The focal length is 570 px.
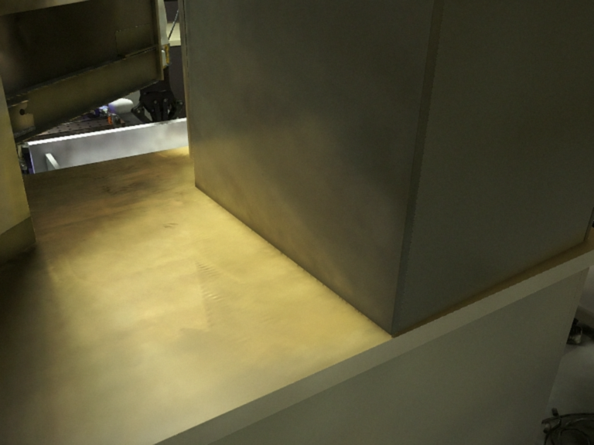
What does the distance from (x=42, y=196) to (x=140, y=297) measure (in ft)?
1.10

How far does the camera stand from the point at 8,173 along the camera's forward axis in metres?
0.69

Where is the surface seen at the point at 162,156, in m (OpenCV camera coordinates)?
(-0.244, -0.120, 1.035)

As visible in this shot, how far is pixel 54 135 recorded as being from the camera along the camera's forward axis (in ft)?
4.77

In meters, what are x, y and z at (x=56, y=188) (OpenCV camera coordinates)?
(-0.380, -0.054, 0.903)

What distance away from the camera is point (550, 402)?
5.692 ft

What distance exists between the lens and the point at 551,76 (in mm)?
579

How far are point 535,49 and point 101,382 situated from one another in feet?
1.69

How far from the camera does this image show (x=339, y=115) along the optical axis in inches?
22.50

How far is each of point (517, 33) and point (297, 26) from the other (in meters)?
0.21

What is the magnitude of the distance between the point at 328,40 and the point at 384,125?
0.354 feet

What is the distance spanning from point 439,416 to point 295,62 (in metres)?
0.50

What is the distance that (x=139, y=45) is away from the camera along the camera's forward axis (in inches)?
37.14

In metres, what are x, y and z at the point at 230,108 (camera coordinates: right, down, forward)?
(-0.089, -0.151, 0.755)

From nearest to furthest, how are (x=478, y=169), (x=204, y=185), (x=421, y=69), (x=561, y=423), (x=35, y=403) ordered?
(x=421, y=69) < (x=35, y=403) < (x=478, y=169) < (x=204, y=185) < (x=561, y=423)

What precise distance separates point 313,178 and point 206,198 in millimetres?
291

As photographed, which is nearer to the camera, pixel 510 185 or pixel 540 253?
pixel 510 185

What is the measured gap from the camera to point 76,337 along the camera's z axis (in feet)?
1.91

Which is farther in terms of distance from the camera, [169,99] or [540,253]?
[169,99]

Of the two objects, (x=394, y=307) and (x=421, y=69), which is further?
(x=394, y=307)

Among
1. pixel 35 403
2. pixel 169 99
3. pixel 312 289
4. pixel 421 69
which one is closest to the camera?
pixel 421 69

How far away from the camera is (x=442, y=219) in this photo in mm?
566

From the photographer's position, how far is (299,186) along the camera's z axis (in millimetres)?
665
